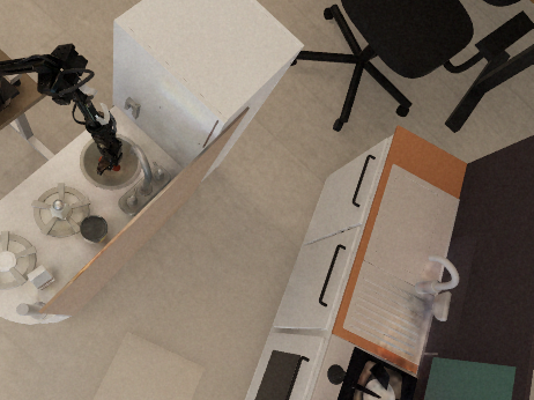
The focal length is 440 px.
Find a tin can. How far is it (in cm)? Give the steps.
Position in the image: (93, 231)
Opposite edges: (93, 215), (93, 243)
Apparent span = 243 - 215 = 28 px
Real span ≈ 7.1 cm
Distance from the camera = focal length * real span / apparent span = 440 * 7.1 / 28 = 111.6 cm
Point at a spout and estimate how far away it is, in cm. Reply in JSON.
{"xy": [143, 162], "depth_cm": 104.5}
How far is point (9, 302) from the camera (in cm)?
103.0
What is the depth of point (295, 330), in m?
1.46
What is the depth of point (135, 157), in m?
1.23
